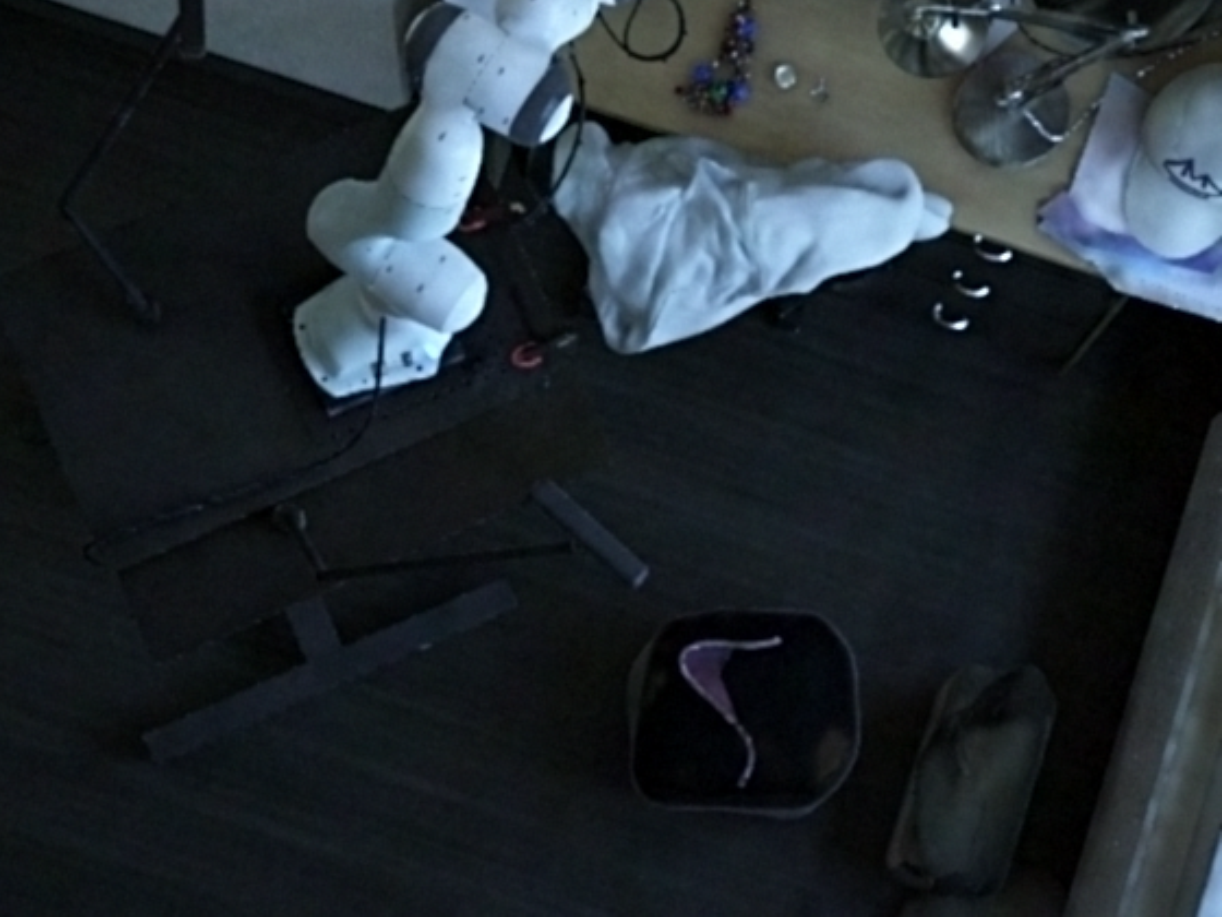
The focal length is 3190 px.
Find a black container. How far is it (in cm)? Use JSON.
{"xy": [714, 743], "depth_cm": 478.6}
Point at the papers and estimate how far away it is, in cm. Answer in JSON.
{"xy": [1111, 123], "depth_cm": 452.3}
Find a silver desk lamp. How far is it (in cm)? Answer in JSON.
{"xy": [956, 38], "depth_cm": 411.9}
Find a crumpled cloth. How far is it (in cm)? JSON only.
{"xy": [671, 228], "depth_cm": 431.9}
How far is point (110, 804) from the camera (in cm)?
509.4
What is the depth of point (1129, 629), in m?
5.155
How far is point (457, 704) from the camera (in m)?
5.128
